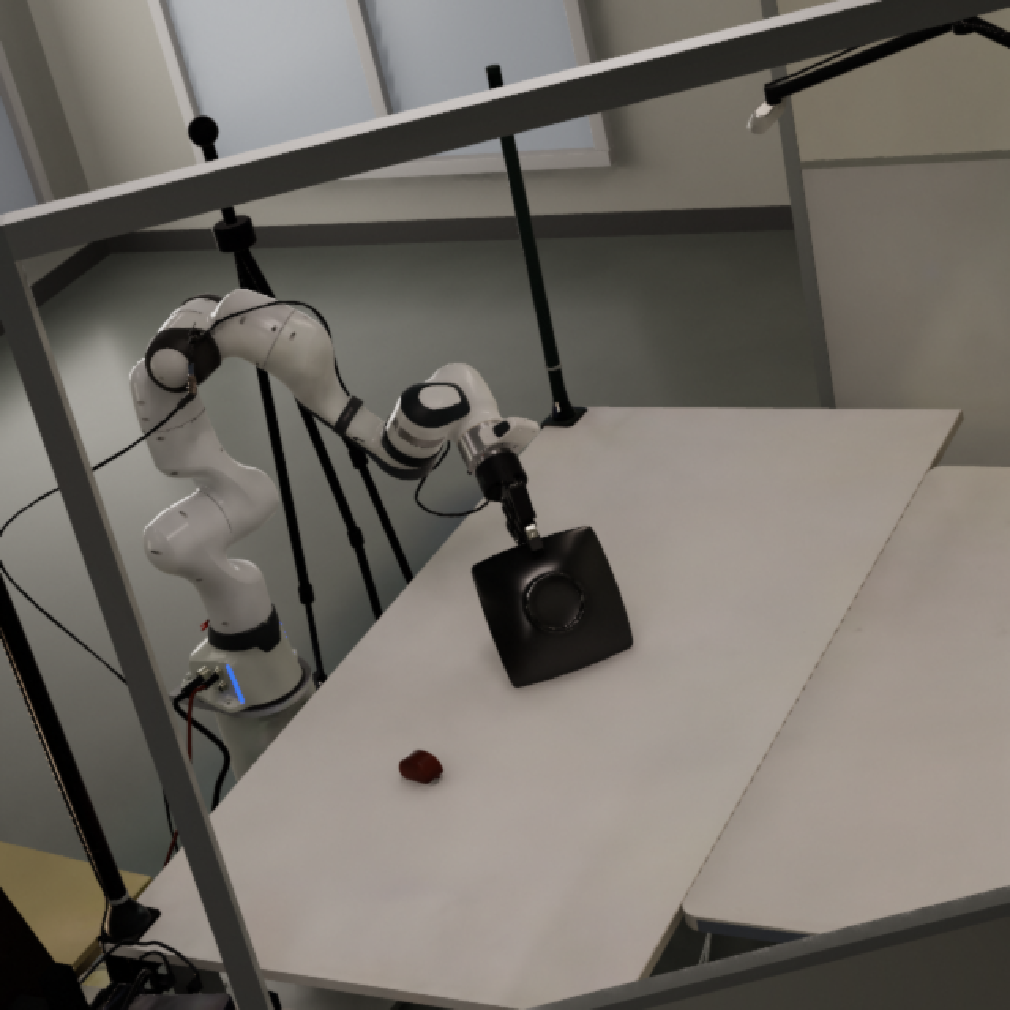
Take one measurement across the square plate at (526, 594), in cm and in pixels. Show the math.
True size ≈ 21.3 cm
Opposite edges: (489, 627), (616, 584)
Size in pixels = √((616 - 489)² + (627 - 584)²) = 134 px
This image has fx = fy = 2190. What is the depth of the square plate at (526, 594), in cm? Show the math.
Depth = focal length · true size / size in pixels = 2190 · 21.3 / 134 = 348.1 cm
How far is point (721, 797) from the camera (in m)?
3.052
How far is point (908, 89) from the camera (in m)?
4.122
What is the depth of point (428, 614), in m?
3.686
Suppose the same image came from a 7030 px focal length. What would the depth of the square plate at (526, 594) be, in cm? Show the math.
Depth = focal length · true size / size in pixels = 7030 · 21.3 / 134 = 1117.5 cm
